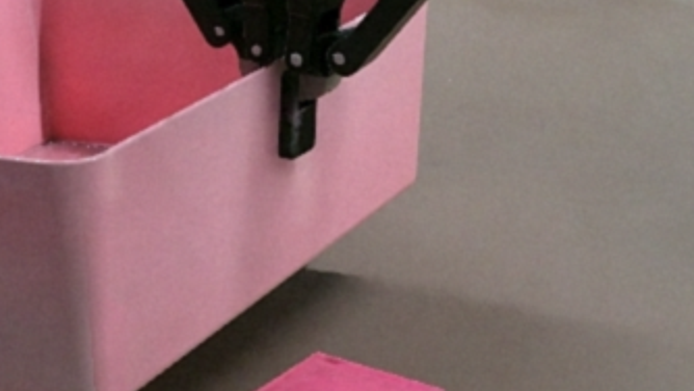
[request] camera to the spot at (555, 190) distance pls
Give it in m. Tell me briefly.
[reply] 1.054 m or so.
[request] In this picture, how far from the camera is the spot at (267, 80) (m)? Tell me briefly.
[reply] That's 0.742 m.
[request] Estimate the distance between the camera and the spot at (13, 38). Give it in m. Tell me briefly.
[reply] 0.978 m or so.
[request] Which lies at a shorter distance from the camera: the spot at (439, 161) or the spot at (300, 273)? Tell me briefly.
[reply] The spot at (300, 273) is nearer.
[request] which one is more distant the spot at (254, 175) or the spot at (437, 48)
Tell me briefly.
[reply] It's the spot at (437, 48).
